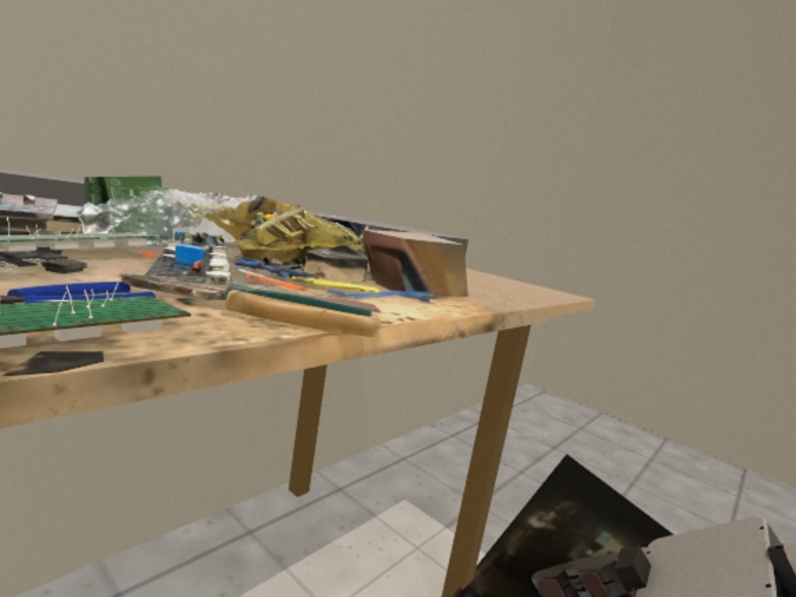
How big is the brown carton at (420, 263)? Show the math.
Real size ≈ 12.2 cm
Endpoints: (367, 260), (465, 267)
Size in pixels = √((465 - 367)² + (267 - 260)²) = 98 px
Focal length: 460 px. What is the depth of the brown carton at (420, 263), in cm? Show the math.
Distance = focal length · real size / size in pixels = 460 · 12.2 / 98 = 57.3 cm
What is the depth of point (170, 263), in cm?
49.1
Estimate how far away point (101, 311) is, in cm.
28.0
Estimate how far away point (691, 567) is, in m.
0.47
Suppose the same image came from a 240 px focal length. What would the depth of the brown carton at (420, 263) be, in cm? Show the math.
Distance = focal length · real size / size in pixels = 240 · 12.2 / 98 = 29.9 cm
